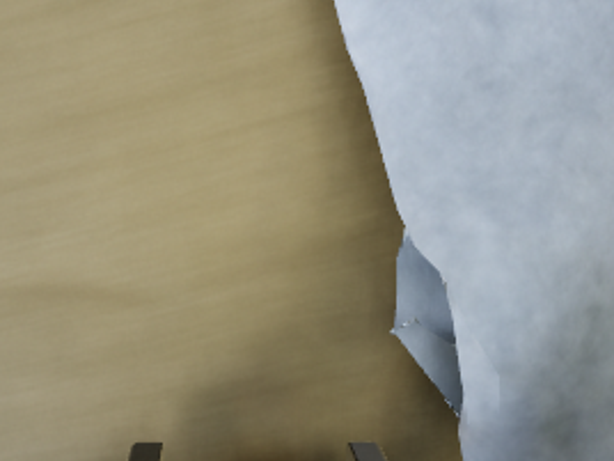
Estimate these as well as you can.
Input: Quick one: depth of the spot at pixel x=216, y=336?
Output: 0.168 meters
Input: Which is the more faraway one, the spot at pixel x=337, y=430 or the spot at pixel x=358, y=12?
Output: the spot at pixel x=337, y=430
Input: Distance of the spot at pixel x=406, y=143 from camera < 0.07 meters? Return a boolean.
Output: false
